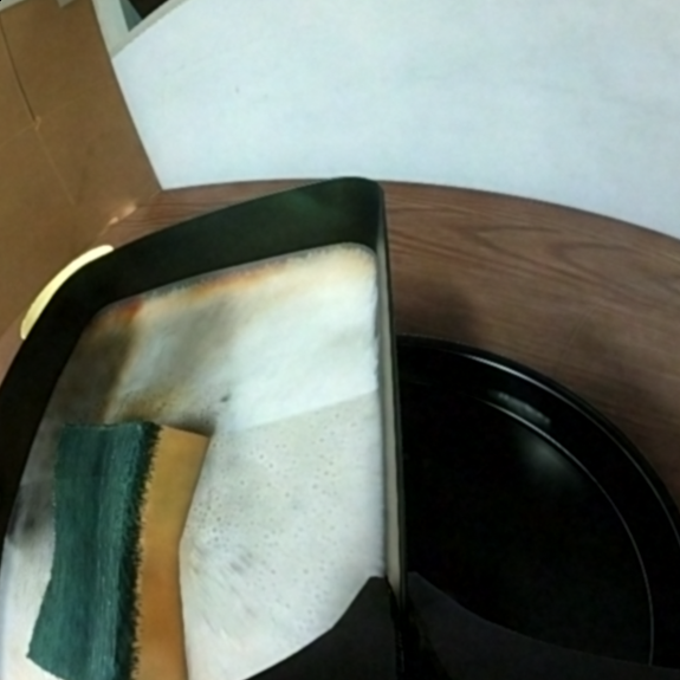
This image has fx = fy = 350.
Operator: Check whether pixel (x=193, y=438) lies at a greater depth than pixel (x=416, y=416).
a) Yes
b) No
Robot: b)
Operator: Find the distance between pixel (x=318, y=477) and the camera.
a) 3.5in
b) 1.7in
c) 0.8in
Robot: a)
Operator: Give the depth of pixel (x=135, y=608) relative to the camera.
a) 2.4in
b) 1.6in
c) 1.1in
Robot: a)
Operator: Which has the larger distance to the camera, pixel (x=251, y=138) or pixel (x=351, y=423)?
a) pixel (x=351, y=423)
b) pixel (x=251, y=138)
Robot: b)
Operator: What's the range from the camera to pixel (x=572, y=228)?
a) 11.6in
b) 5.7in
Robot: a)
Operator: How far would I have to move to get from pixel (x=318, y=477) to pixel (x=135, y=608) in a straight line?
a) 2.5in
b) 1.3in
Robot: a)
